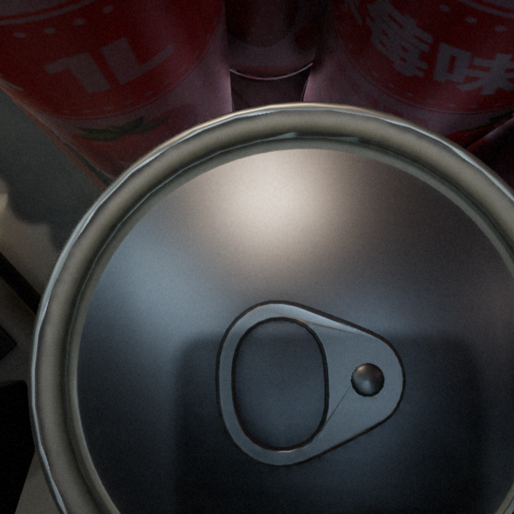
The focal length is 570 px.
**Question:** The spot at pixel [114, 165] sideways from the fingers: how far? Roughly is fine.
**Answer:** Best guess: 6 cm left.

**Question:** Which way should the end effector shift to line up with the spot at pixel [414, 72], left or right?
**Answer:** That's right.

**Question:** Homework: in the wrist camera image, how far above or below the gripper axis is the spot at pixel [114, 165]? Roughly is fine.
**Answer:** 2 cm up.

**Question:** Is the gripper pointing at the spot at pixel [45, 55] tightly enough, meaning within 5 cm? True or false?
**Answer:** False.

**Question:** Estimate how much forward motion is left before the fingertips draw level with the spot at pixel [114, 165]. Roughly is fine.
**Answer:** 14 cm from the fingertips.

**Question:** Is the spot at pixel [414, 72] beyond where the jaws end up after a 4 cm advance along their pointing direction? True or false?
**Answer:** True.

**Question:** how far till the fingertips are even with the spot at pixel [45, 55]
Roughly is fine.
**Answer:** Roughly 4 cm ahead of the tips.

